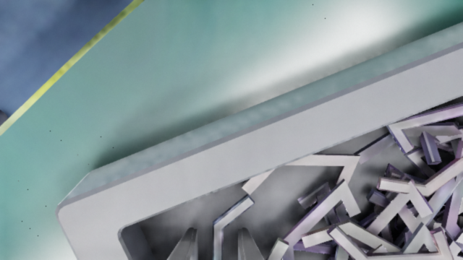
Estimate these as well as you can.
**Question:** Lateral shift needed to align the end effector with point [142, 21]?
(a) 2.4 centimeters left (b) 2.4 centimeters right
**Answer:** a

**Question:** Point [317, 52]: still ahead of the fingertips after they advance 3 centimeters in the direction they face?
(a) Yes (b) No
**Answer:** b

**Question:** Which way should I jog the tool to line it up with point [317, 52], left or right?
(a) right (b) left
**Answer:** a

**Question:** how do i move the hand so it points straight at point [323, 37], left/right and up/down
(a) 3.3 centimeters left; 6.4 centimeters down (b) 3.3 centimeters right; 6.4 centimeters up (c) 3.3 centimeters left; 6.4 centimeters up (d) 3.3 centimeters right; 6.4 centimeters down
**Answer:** b

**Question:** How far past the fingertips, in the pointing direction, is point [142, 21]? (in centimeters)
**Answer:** 1.3 centimeters

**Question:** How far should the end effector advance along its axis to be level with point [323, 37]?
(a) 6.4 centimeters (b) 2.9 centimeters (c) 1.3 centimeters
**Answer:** c

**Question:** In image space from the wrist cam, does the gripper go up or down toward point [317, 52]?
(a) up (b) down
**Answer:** a

